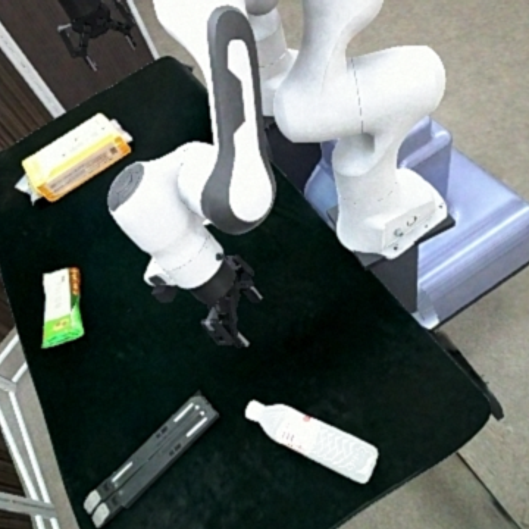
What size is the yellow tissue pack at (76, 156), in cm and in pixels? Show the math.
Physical span ≈ 31.8 cm
Edges: (23, 190), (121, 128)
Apparent span = √((121 − 23)² + (190 − 128)²) = 116 px
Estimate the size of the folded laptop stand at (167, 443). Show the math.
Physical span ≈ 27.5 cm
Edges: (92, 516), (209, 404)
Apparent span = √((209 − 92)² + (516 − 404)²) = 162 px
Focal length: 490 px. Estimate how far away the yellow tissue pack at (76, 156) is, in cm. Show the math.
Distance = focal length × physical span ÷ apparent span = 490 × 31.8 ÷ 116 = 134.3 cm
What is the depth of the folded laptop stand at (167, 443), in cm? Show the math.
Distance = focal length × physical span ÷ apparent span = 490 × 27.5 ÷ 162 = 83.2 cm
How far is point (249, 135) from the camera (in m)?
0.587
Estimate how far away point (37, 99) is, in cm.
195.6
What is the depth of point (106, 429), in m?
0.953
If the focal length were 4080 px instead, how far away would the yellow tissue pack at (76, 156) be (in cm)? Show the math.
Distance = focal length × physical span ÷ apparent span = 4080 × 31.8 ÷ 116 = 1118.5 cm
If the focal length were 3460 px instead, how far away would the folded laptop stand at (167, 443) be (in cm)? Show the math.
Distance = focal length × physical span ÷ apparent span = 3460 × 27.5 ÷ 162 = 587.3 cm
